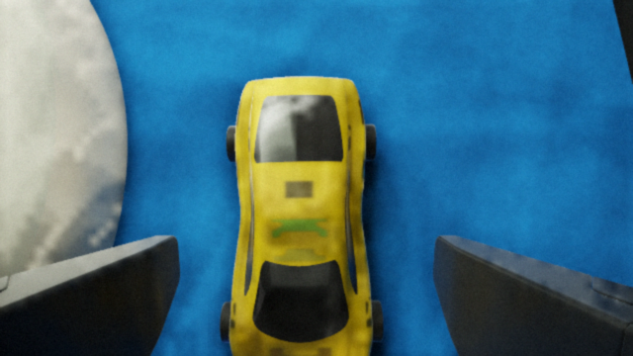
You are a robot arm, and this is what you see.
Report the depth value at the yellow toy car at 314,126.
Around 10.1 centimeters.
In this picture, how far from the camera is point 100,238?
Around 11.0 centimeters.
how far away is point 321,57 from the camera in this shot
Around 12.5 centimeters.
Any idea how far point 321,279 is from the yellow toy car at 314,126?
Around 3.5 centimeters.
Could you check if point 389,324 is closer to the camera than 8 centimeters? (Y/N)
N.
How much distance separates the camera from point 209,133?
Around 12.1 centimeters.
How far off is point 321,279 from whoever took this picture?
Around 9.5 centimeters.
